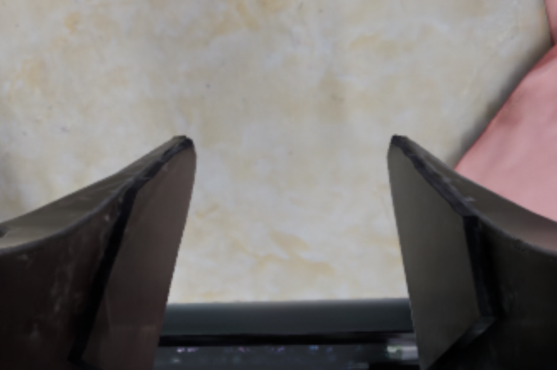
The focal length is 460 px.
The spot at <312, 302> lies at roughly 328 mm from the camera.
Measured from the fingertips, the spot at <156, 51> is 210 mm away.
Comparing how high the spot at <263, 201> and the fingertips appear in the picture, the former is lower.
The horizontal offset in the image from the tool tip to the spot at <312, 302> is 4 mm right.
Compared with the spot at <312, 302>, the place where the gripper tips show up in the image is higher.
